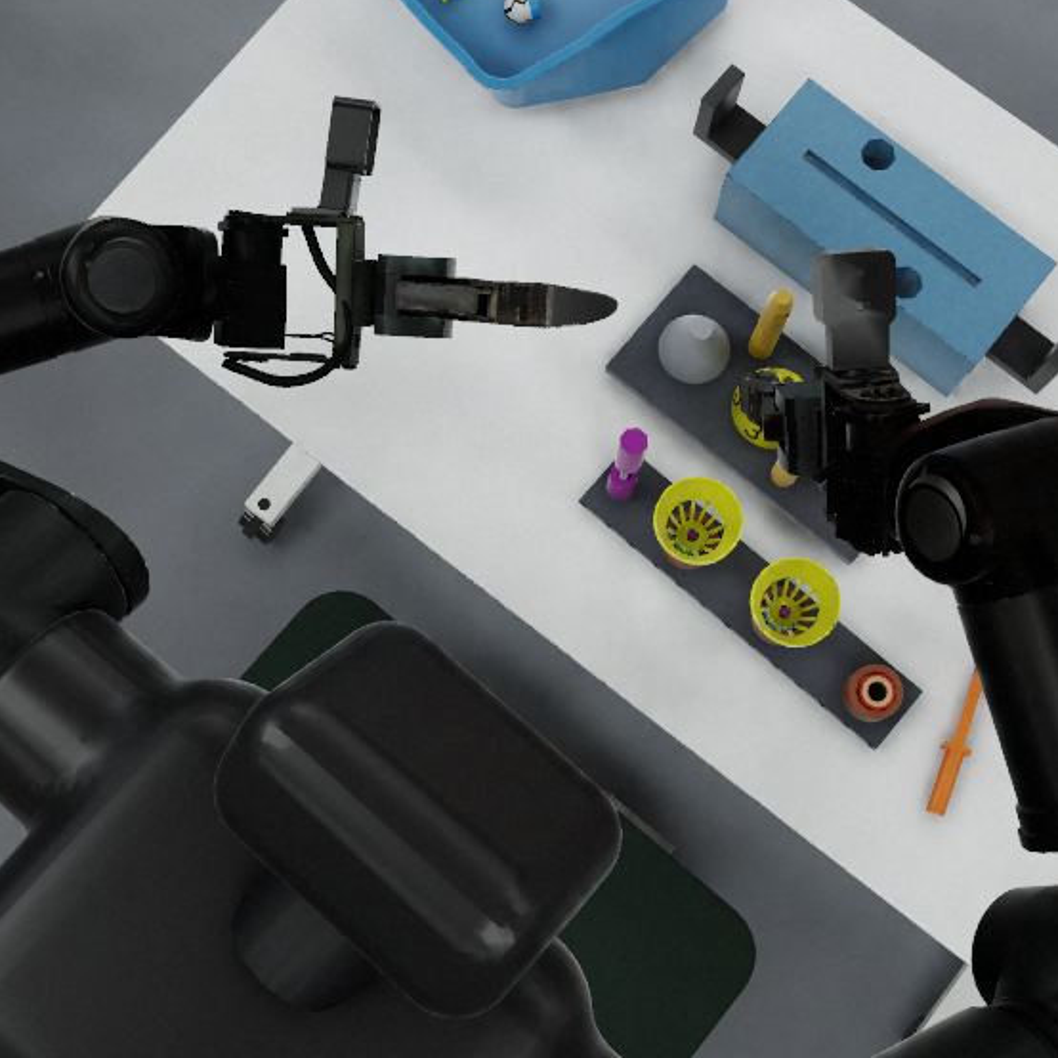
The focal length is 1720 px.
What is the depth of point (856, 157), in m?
1.355
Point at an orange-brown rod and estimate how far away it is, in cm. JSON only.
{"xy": [944, 791], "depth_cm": 132.0}
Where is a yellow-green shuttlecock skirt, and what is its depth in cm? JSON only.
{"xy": [822, 585], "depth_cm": 128.5}
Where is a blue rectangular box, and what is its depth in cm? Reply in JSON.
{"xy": [952, 254], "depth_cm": 133.9}
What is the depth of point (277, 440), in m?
2.202
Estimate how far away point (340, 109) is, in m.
1.119
